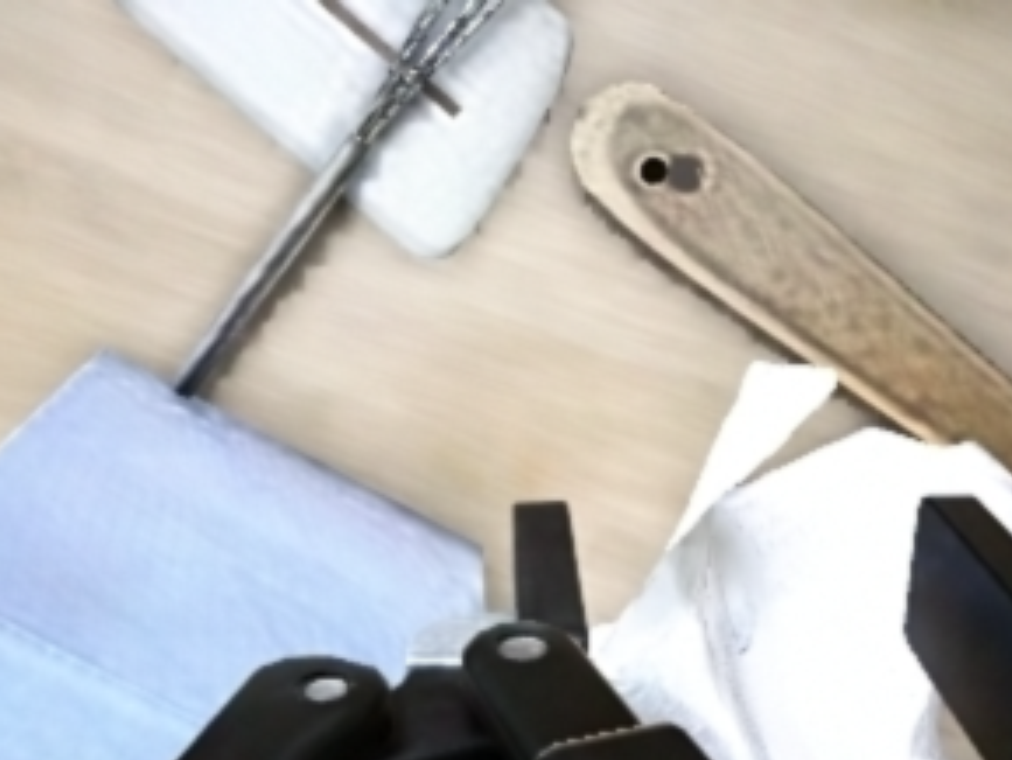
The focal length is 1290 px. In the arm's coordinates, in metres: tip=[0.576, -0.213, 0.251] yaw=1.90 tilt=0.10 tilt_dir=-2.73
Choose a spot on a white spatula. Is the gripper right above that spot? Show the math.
White spatula: at (513, 75)
Spot straight below the gripper: (618, 346)
Offset right in the picture ≈ -0.025 m
Offset up in the picture ≈ 0.065 m
Picture right, in the arm's axes = (cos(yaw), sin(yaw)) = (cos(1.90), sin(1.90)) = (-0.323, 0.946)
Picture up, in the arm's axes = (-sin(yaw), cos(yaw)) = (-0.946, -0.323)
Move = offset right × picture right + offset up × picture up = -0.025 × (-0.323, 0.946) + 0.065 × (-0.946, -0.323) = (-0.053, -0.045) m
Target = tip + move = (0.576, -0.213) + (-0.053, -0.045) = (0.523, -0.258) m
Distance to move = √((-0.053)² + (-0.045)²) = 0.070 m
Lined up (within 0.02 m)? 0.070 ≥ 0.02, so no
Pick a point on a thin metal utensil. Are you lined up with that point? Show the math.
Thin metal utensil: at (295, 236)
Spot straight below the gripper: (618, 346)
Offset right in the picture ≈ -0.077 m
Offset up in the picture ≈ 0.028 m
Picture right, in the arm's axes = (cos(yaw), sin(yaw)) = (cos(1.90), sin(1.90)) = (-0.323, 0.946)
Picture up, in the arm's axes = (-sin(yaw), cos(yaw)) = (-0.946, -0.323)
Move = offset right × picture right + offset up × picture up = -0.077 × (-0.323, 0.946) + 0.028 × (-0.946, -0.323) = (-0.002, -0.082) m
Target = tip + move = (0.576, -0.213) + (-0.002, -0.082) = (0.574, -0.295) m
Distance to move = √((-0.002)² + (-0.082)²) = 0.082 m
Lined up (within 0.02 m)? 0.082 ≥ 0.02, so no
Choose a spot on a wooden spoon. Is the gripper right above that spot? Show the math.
Wooden spoon: at (817, 260)
Spot straight below the gripper: (618, 346)
Offset right in the picture ≈ 0.048 m
Offset up in the picture ≈ 0.022 m
Picture right, in the arm's axes = (cos(yaw), sin(yaw)) = (cos(1.90), sin(1.90)) = (-0.323, 0.946)
Picture up, in the arm's axes = (-sin(yaw), cos(yaw)) = (-0.946, -0.323)
Move = offset right × picture right + offset up × picture up = 0.048 × (-0.323, 0.946) + 0.022 × (-0.946, -0.323) = (-0.036, 0.038) m
Target = tip + move = (0.576, -0.213) + (-0.036, 0.038) = (0.540, -0.175) m
Distance to move = √((-0.036)² + 0.038²) = 0.052 m
Lined up (within 0.02 m)? 0.052 ≥ 0.02, so no
